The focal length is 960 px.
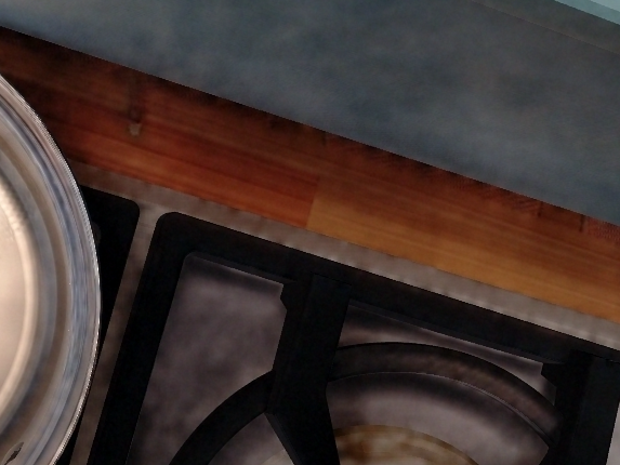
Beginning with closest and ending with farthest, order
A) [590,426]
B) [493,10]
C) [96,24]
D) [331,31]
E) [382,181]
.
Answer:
[493,10] < [331,31] < [96,24] < [590,426] < [382,181]

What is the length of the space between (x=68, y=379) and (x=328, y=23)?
0.084 meters

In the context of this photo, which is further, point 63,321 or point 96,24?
point 63,321

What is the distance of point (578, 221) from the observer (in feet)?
0.796

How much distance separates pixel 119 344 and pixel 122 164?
0.041 m

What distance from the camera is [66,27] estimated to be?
0.144m

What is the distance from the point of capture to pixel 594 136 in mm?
113

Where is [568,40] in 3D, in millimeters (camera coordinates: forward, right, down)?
(78, 21, -16)

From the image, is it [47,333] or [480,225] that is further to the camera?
[480,225]

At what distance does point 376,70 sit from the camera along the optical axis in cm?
11.1

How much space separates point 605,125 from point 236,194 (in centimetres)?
12.5

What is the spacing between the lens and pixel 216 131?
220mm

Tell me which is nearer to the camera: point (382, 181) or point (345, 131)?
point (345, 131)

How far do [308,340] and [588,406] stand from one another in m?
0.063

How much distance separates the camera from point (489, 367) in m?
0.207

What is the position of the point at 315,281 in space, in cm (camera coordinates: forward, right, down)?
(19.2, 0.1, 1.0)

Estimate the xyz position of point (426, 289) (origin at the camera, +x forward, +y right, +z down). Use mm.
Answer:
(218, 26, 13)

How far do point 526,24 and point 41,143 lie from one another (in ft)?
0.318

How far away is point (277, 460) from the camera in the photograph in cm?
20.7

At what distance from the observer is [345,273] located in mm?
203

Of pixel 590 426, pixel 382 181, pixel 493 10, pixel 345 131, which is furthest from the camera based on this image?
pixel 382 181

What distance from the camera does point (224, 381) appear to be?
206 mm

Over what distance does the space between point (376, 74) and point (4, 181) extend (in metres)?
0.091
